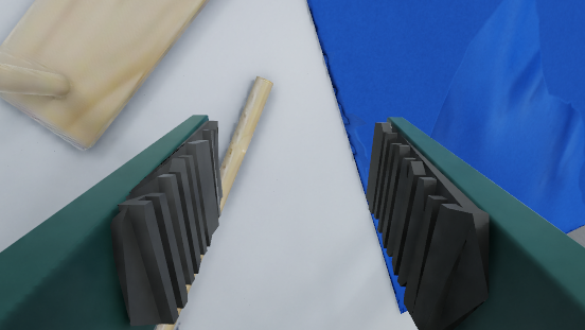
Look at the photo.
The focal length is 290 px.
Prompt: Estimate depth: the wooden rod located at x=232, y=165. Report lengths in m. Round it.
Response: Roughly 0.25 metres.

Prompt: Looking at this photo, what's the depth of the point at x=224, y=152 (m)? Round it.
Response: I'd say 0.26 metres.

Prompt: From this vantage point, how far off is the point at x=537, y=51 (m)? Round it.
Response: 0.30 metres or so.

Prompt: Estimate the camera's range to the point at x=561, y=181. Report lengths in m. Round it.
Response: It's roughly 0.35 metres from the lens.

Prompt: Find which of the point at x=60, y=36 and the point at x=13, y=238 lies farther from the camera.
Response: The farther one is the point at x=13, y=238.

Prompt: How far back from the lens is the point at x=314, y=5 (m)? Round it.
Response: Close to 0.25 metres.

